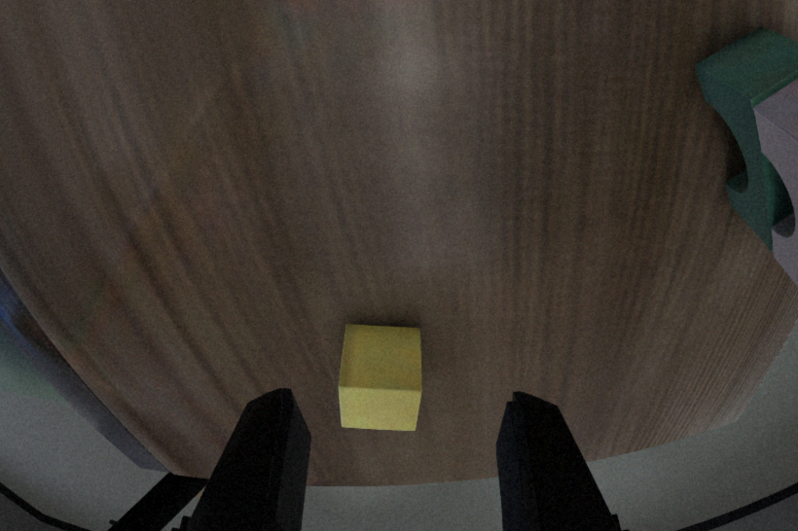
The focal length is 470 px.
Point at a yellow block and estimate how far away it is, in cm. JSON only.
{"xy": [392, 370], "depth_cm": 15.7}
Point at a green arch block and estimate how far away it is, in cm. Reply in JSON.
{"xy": [731, 73], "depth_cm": 10.5}
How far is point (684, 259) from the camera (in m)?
0.160
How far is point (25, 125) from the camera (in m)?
0.129
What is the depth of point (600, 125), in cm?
13.1
